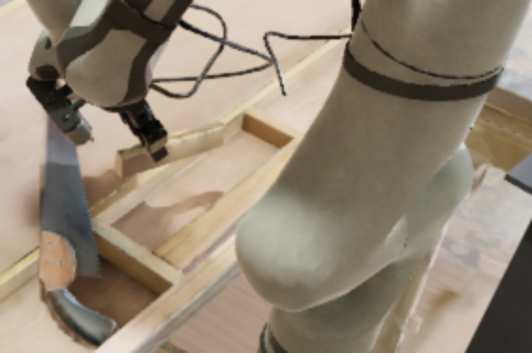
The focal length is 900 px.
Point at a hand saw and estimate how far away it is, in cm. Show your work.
Location: (70, 230)
Endpoints: (39, 234), (92, 222)
Span in the image = √((92 − 39)² + (234 − 222)²) = 54 px
Actual span ≈ 7.7 cm
Distance from the camera = focal length × actual span ÷ span in the image = 900 × 7.7 ÷ 54 = 128.3 cm
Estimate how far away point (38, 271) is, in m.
1.174
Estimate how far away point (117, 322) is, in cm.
118.3
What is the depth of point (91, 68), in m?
0.868
